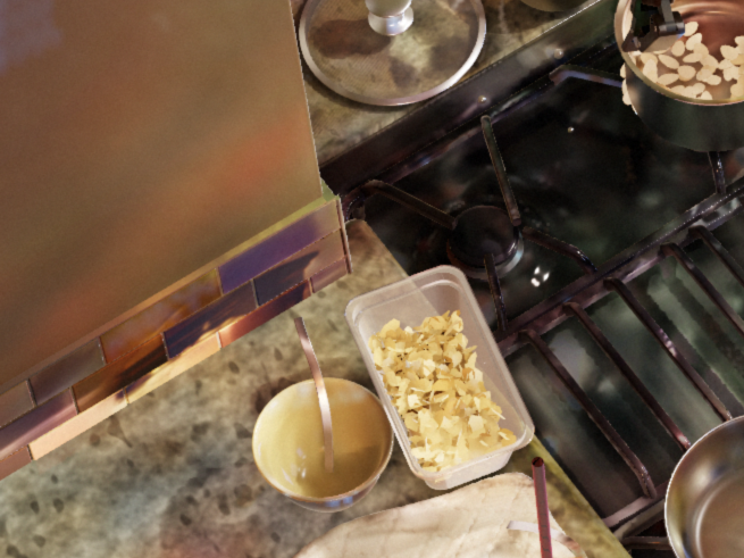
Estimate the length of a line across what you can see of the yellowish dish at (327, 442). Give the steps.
Physical size ~ 11.7 cm
Edge pixels: (260, 472), (355, 382)
Size in the image = sqrt((355 - 260)**2 + (472 - 382)**2) = 131 px
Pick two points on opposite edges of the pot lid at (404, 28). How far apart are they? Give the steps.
Physical size ~ 18.6 cm
Edge pixels: (299, 28), (485, 28)
Size in the image = 485 - 299 = 186 px
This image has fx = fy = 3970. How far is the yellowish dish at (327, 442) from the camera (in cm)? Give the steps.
Depth = focal length * physical size / size in the image = 3970 * 11.7 / 131 = 354.6 cm
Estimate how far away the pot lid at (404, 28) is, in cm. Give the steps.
Depth = focal length * physical size / size in the image = 3970 * 18.6 / 186 = 397.0 cm
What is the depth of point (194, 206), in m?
3.390
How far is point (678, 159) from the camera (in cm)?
386.2
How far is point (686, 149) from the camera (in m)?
3.863
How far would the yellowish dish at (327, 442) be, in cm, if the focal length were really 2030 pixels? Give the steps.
Depth = focal length * physical size / size in the image = 2030 * 11.7 / 131 = 181.3 cm
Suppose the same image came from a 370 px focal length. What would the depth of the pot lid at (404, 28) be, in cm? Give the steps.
Depth = focal length * physical size / size in the image = 370 * 18.6 / 186 = 37.0 cm
